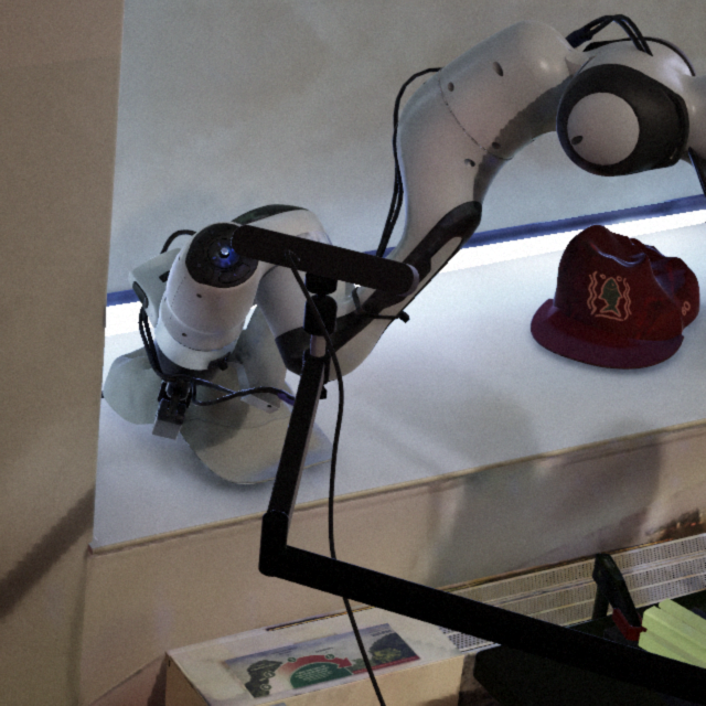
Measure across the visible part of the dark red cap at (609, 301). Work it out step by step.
Real span ≈ 17.4 cm
Opposite edges: (557, 277), (683, 337)
Span in pixels = √((683 − 557)² + (337 − 277)²) = 140 px
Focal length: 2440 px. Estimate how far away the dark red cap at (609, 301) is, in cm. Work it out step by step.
Depth = focal length × real span / span in pixels = 2440 × 17.4 / 140 = 303.3 cm
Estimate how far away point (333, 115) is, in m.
2.894
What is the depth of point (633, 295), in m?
3.028
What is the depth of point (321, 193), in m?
2.951
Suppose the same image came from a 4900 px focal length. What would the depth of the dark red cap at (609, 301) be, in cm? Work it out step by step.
Depth = focal length × real span / span in pixels = 4900 × 17.4 / 140 = 609.0 cm
